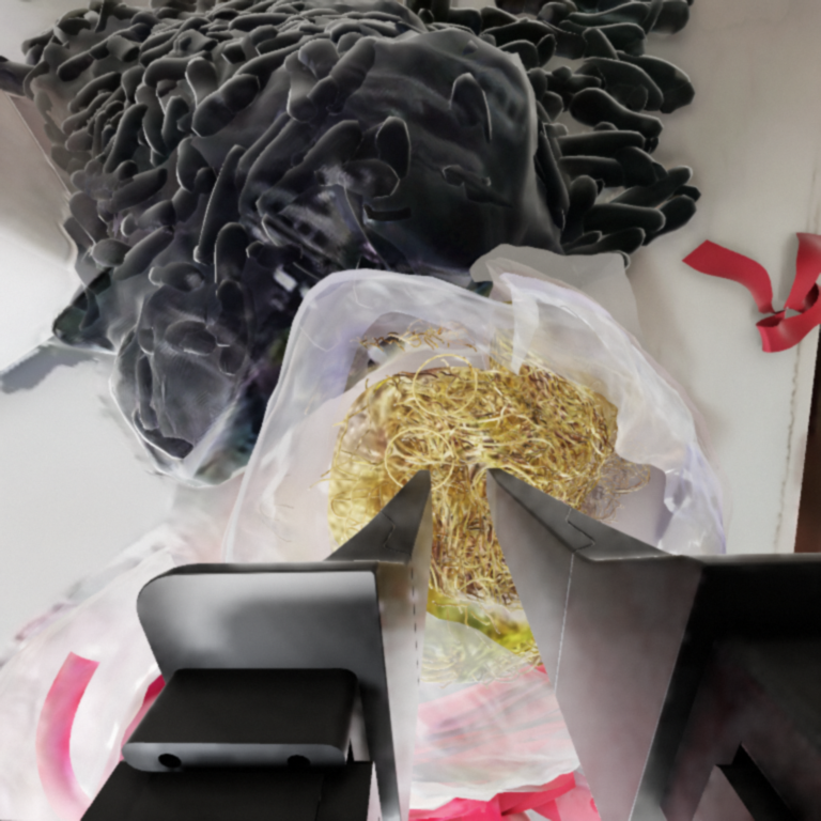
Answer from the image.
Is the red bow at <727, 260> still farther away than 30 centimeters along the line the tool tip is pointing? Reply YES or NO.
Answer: NO.
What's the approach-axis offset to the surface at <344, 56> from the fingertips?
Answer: Approximately 8.7 centimeters.
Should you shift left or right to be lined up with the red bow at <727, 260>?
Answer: Right.
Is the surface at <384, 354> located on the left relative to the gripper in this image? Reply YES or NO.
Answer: YES.
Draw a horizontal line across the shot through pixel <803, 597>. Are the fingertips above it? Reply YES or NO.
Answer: YES.
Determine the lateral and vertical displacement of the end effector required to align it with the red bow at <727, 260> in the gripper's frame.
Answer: Right 19.1 centimeters / up 9.2 centimeters.
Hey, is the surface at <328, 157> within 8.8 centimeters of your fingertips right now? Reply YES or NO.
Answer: NO.
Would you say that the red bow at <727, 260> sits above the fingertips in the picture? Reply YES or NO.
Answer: YES.
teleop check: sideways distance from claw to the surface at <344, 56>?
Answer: Left 5.0 centimeters.
